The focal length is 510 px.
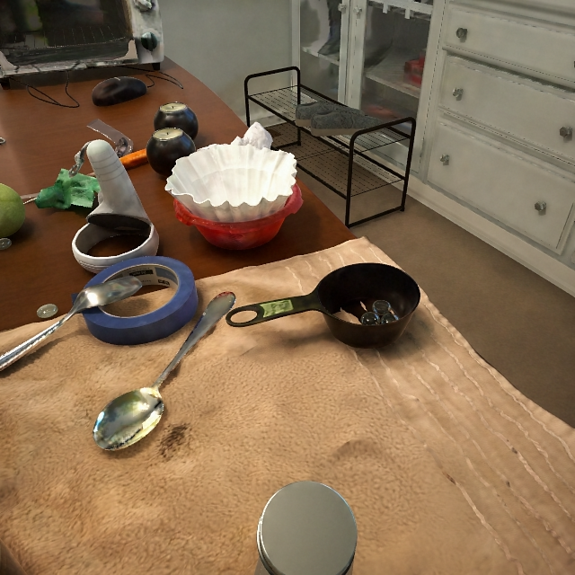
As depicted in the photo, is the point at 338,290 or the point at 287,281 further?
the point at 287,281

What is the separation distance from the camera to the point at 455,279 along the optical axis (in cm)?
175.6

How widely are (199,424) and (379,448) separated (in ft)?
0.447

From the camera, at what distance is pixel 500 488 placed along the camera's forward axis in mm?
338

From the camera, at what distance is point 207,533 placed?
1.055 ft

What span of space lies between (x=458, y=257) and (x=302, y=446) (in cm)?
162.8

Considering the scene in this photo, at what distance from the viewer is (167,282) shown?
0.522m

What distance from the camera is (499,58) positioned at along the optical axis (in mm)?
1589

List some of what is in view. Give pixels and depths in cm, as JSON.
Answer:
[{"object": "black shoe rack", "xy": [371, 128], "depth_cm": 178.7}, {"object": "computer mouse", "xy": [111, 89], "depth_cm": 95.8}, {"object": "black measuring cup", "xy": [349, 296], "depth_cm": 48.6}, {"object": "metal spoon", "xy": [105, 289], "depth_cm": 46.8}, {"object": "jar lid", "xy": [317, 522], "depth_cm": 21.8}, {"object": "drawer", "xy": [550, 214], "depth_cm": 165.5}]

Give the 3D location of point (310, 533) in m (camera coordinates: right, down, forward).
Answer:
(0.010, 0.104, 0.215)

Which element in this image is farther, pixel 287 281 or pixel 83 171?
pixel 83 171

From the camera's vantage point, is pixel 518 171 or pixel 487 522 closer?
pixel 487 522

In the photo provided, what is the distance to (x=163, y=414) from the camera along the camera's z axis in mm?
397

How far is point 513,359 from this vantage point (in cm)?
146.2

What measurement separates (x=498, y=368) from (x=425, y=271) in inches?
18.54

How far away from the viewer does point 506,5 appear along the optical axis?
1.561 metres

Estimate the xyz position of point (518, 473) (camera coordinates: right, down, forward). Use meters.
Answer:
(0.159, 0.127, 0.348)

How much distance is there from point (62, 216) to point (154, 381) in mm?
336
